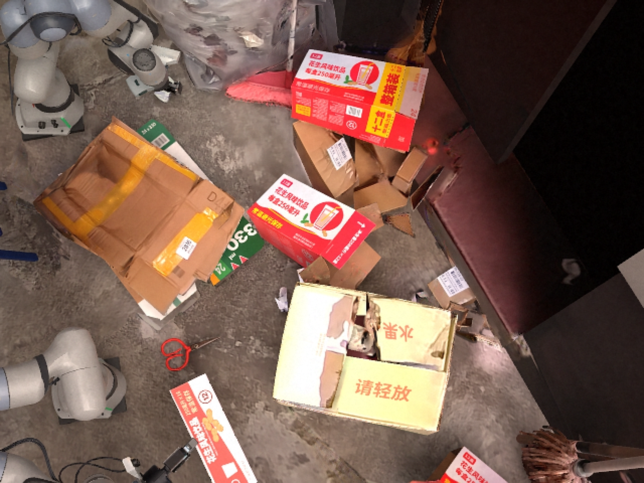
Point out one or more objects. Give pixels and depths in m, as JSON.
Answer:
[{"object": "pale yellow fruit carton", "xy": [385, 403], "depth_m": 2.395}, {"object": "pink broom", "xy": [278, 87], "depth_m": 2.954}]

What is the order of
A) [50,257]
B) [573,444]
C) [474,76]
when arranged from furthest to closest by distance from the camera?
[50,257] → [474,76] → [573,444]

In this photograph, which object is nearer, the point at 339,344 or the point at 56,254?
the point at 339,344

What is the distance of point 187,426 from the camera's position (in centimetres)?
241.6

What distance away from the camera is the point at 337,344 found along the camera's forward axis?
2449 millimetres

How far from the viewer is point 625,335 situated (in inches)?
77.06

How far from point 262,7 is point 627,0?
4.199 ft

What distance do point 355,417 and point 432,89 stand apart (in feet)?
3.659

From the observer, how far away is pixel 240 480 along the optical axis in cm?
238.9

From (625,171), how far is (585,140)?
162mm

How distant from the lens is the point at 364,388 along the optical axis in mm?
2416

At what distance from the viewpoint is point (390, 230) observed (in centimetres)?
285.6

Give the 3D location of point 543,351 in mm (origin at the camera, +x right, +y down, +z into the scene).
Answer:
(629, 312, 2466)

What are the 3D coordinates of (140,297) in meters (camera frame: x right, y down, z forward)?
(-0.568, 0.175, 2.722)

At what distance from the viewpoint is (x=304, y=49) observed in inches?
119.08

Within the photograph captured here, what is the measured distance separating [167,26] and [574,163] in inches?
54.48

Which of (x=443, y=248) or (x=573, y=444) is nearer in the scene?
(x=573, y=444)

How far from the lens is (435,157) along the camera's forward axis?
277.8 cm
